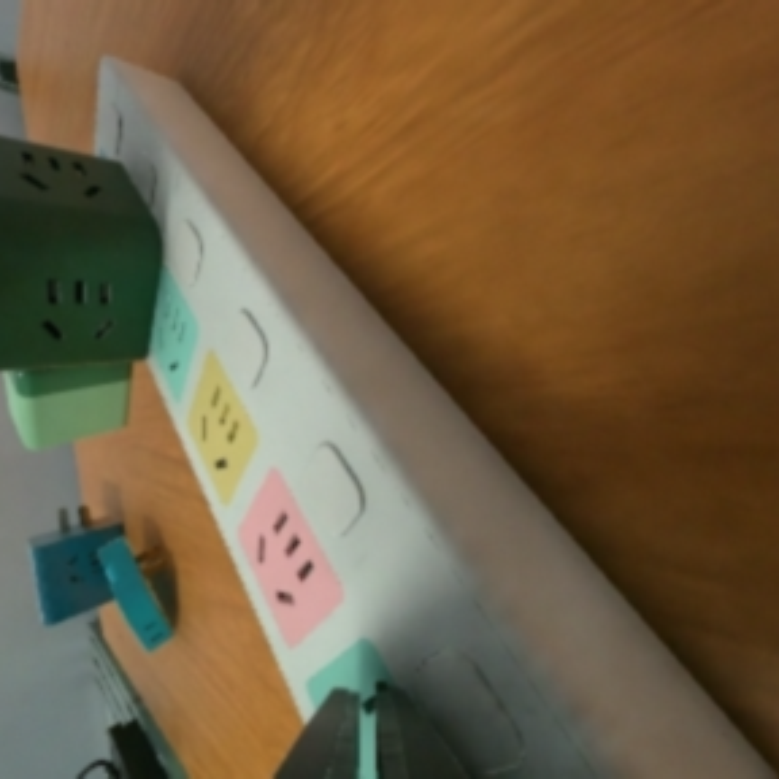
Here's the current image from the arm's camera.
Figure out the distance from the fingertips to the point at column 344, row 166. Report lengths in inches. Something like 5.0in.
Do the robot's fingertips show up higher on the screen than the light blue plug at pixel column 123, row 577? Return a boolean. False.
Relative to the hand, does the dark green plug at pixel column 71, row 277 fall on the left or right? left
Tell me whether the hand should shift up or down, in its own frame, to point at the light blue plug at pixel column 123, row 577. For pointing at the light blue plug at pixel column 123, row 577, the required vertical shift in the gripper frame is down.
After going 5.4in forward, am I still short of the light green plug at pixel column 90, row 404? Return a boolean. false
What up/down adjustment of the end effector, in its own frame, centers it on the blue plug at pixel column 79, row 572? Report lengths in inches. For the arm to point straight at the blue plug at pixel column 79, row 572, its up/down shift in the tool frame is 3.3in down.
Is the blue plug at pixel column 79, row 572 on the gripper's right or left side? Pretty sure it's left.
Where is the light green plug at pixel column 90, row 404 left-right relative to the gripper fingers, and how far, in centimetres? Roughly 11.2cm left for the light green plug at pixel column 90, row 404.
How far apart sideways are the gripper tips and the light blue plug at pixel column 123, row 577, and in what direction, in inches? For the light blue plug at pixel column 123, row 577: 5.9in left.
